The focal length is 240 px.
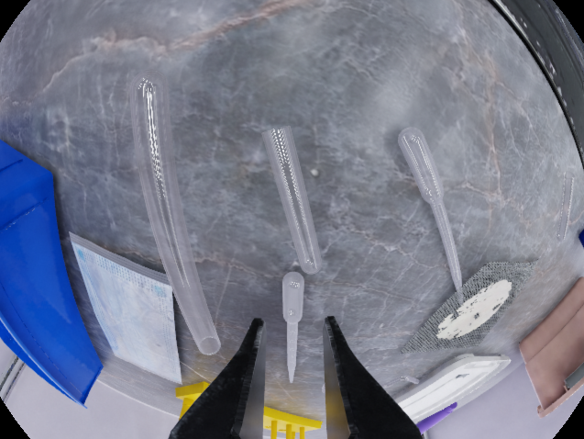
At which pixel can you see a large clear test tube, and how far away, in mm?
[168,211], 97 mm

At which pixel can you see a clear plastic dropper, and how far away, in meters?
(294, 292), 0.122 meters

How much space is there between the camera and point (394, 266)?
0.132m

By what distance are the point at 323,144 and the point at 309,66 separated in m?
0.035

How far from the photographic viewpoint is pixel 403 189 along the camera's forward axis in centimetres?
10.9

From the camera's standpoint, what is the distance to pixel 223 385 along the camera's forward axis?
7.1cm

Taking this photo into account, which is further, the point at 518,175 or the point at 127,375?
the point at 127,375

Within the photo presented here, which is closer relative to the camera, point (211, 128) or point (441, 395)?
point (211, 128)

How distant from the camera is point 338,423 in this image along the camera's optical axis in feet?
0.219

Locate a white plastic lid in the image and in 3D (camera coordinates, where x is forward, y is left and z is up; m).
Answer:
[441, 386], at (0.247, -0.231, -0.257)

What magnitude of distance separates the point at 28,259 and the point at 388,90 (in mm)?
243

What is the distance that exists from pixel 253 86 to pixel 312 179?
5.0 cm

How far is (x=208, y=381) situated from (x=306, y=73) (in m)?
0.297

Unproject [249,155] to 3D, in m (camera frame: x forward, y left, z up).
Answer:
(0.102, 0.019, 0.029)

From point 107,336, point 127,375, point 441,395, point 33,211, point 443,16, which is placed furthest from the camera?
point 441,395

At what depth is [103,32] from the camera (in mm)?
66

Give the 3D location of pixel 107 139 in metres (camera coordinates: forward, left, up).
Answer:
(0.094, 0.100, 0.043)

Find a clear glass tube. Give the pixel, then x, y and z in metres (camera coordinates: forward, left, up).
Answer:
[288,186], at (0.096, 0.002, 0.013)

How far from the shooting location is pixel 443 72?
0.080 meters

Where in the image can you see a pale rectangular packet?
(116, 296)

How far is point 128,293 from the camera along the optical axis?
137mm

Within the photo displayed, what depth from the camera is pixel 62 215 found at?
0.379 ft
